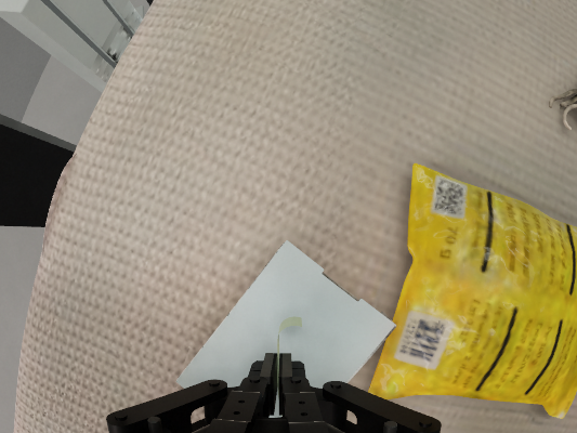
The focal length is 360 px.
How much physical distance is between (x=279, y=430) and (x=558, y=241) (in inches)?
9.35

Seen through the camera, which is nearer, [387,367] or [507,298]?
[507,298]

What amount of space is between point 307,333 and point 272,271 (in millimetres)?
47

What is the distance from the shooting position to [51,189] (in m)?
0.496

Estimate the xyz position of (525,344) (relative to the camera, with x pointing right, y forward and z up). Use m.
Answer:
(0.171, 0.205, -0.091)

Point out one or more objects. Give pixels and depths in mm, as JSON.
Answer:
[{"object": "yellow snack bag", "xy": [525, 341], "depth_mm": 205}]

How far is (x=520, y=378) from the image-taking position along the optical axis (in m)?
0.215

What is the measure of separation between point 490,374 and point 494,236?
10.5 centimetres

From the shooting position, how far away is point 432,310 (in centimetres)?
22.9

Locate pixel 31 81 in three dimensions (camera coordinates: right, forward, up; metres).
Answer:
(-0.929, 0.996, 0.495)

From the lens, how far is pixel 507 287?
205 millimetres

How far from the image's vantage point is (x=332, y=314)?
0.726 ft

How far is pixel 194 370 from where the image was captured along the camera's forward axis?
8.68 inches

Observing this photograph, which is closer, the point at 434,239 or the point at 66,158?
the point at 434,239

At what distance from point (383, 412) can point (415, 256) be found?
5.71 inches

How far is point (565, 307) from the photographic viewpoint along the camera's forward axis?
20.6 centimetres

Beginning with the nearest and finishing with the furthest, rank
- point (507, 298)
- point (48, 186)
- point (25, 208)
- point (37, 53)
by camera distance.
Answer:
point (507, 298) → point (25, 208) → point (48, 186) → point (37, 53)

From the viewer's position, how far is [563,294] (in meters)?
0.206
